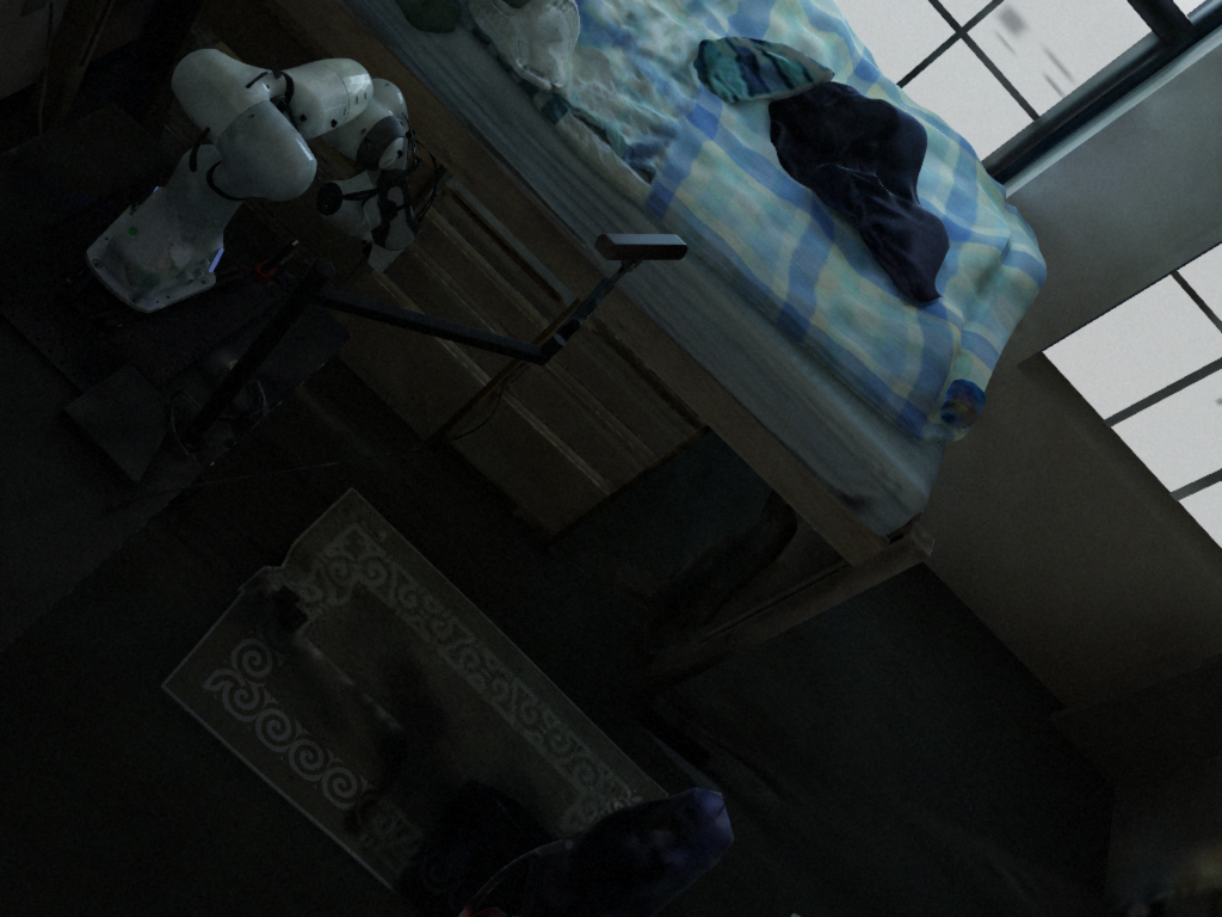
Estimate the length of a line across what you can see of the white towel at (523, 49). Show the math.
Actual size ≈ 14.5 cm
Opposite edges: (523, 6), (523, 78)
Apparent size = 78 - 6 = 72 px
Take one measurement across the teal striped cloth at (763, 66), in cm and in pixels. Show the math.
Actual size ≈ 13.5 cm
Opposite edges: (762, 39), (766, 97)
Apparent size = √((766 - 762)² + (97 - 39)²) = 58 px
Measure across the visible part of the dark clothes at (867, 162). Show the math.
Actual size ≈ 53.9 cm
Opposite edges: (801, 93), (949, 248)
Apparent size = √((949 - 801)² + (248 - 93)²) = 214 px
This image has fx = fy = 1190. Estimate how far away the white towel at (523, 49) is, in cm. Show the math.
Depth = focal length · actual size / apparent size = 1190 · 14.5 / 72 = 239.7 cm
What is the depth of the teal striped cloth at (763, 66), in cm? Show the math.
Depth = focal length · actual size / apparent size = 1190 · 13.5 / 58 = 277.0 cm
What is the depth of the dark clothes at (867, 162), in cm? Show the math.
Depth = focal length · actual size / apparent size = 1190 · 53.9 / 214 = 299.7 cm
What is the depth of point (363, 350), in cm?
304.7
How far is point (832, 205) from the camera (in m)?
2.769
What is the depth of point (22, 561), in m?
1.692
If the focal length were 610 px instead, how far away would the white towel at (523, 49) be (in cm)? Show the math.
Depth = focal length · actual size / apparent size = 610 · 14.5 / 72 = 122.8 cm
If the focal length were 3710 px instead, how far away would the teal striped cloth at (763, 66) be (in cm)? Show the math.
Depth = focal length · actual size / apparent size = 3710 · 13.5 / 58 = 863.5 cm
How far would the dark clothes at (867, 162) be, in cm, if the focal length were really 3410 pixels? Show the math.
Depth = focal length · actual size / apparent size = 3410 · 53.9 / 214 = 858.9 cm
